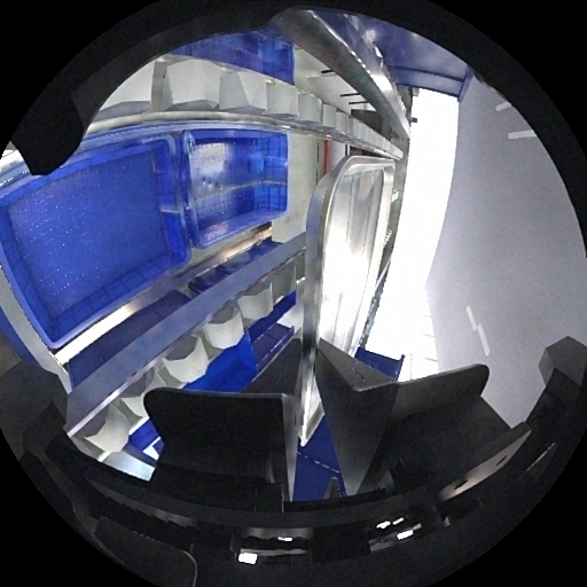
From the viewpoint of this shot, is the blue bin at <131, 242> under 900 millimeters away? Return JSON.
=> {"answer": true}
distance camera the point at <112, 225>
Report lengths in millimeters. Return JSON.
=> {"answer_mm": 432}
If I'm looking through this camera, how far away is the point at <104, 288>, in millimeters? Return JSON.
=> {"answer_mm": 450}
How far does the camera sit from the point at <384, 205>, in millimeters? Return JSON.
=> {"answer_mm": 171}
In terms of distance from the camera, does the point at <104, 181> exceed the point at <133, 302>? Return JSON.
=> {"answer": false}
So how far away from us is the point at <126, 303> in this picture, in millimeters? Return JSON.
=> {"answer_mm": 522}
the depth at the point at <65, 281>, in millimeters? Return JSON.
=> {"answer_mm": 351}
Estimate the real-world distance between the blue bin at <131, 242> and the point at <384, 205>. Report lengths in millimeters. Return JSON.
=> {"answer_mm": 630}
